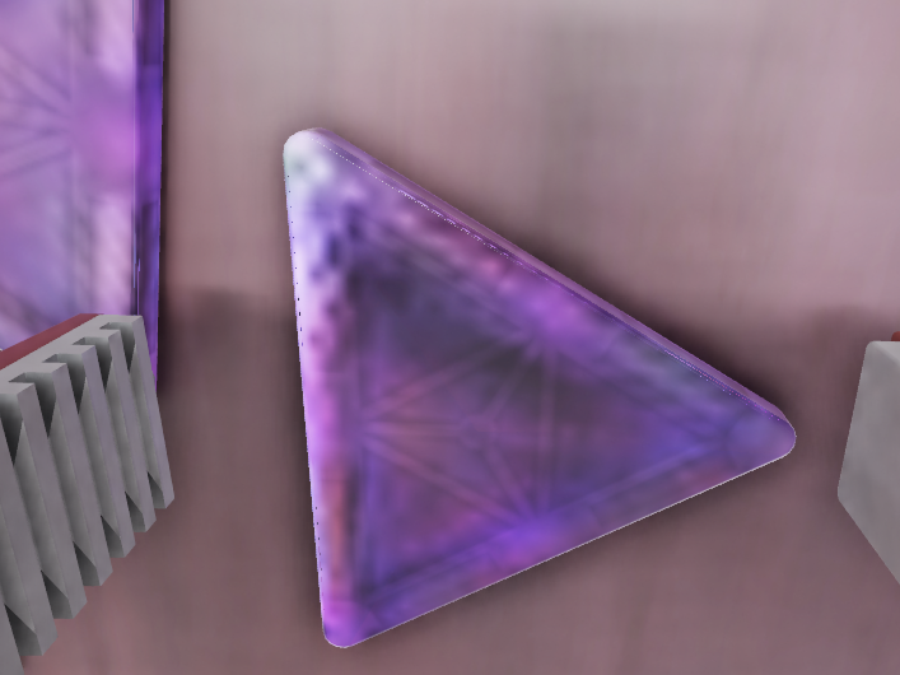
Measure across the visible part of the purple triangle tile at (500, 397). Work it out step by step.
Physical size ≈ 5.3 cm
Edges: (403, 175), (567, 551)
Size in the image = √((567 − 403)² + (551 − 175)²) = 410 px
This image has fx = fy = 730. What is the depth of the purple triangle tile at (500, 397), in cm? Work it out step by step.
Distance from the camera = focal length × physical size ÷ size in the image = 730 × 5.3 ÷ 410 = 9.4 cm
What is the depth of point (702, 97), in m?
0.083
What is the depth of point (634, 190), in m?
0.087
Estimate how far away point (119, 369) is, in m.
0.065
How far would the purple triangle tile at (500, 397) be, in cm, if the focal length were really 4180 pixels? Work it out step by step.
Distance from the camera = focal length × physical size ÷ size in the image = 4180 × 5.3 ÷ 410 = 54.0 cm
